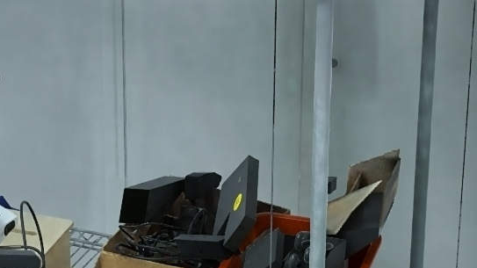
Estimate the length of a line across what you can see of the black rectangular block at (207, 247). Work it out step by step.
True size ≈ 4.0 cm
Edges: (207, 258), (208, 235)
Apparent size = √((208 − 207)² + (258 − 235)²) = 23 px
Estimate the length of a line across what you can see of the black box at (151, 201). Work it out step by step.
True size ≈ 7.2 cm
Edges: (146, 181), (157, 220)
Apparent size = √((157 − 146)² + (220 − 181)²) = 41 px
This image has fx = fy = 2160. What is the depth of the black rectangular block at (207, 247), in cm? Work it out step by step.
Depth = focal length × true size ÷ apparent size = 2160 × 4.0 ÷ 23 = 375.7 cm
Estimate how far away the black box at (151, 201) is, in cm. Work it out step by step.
Depth = focal length × true size ÷ apparent size = 2160 × 7.2 ÷ 41 = 379.3 cm
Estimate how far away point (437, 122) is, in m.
4.438
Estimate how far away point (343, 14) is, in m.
4.401
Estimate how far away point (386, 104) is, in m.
4.460
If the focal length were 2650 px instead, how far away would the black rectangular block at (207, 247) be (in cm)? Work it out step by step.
Depth = focal length × true size ÷ apparent size = 2650 × 4.0 ÷ 23 = 460.9 cm
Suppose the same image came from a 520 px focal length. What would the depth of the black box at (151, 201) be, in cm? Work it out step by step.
Depth = focal length × true size ÷ apparent size = 520 × 7.2 ÷ 41 = 91.3 cm
